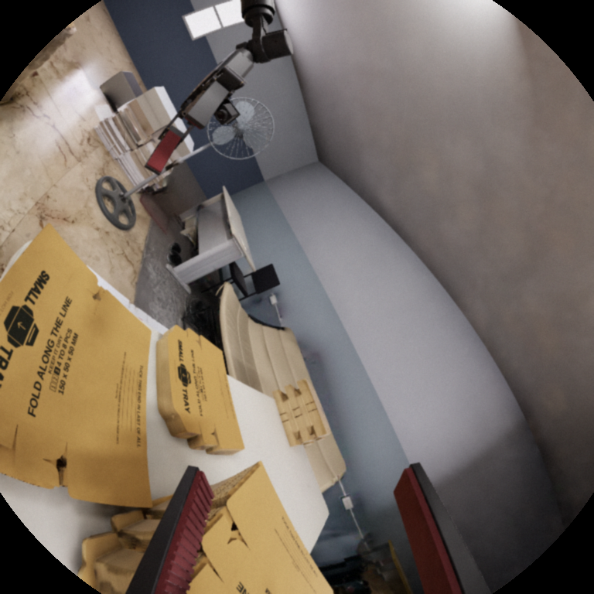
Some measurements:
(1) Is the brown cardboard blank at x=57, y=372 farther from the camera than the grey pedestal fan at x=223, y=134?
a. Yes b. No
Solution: b
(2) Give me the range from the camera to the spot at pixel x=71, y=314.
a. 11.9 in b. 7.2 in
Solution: b
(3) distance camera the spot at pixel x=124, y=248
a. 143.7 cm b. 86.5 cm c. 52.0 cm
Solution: a
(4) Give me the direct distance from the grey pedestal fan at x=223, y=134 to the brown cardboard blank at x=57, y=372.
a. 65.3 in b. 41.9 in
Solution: a
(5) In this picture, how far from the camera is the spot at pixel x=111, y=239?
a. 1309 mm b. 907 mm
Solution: a
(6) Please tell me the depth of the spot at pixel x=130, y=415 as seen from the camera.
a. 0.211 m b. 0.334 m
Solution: a
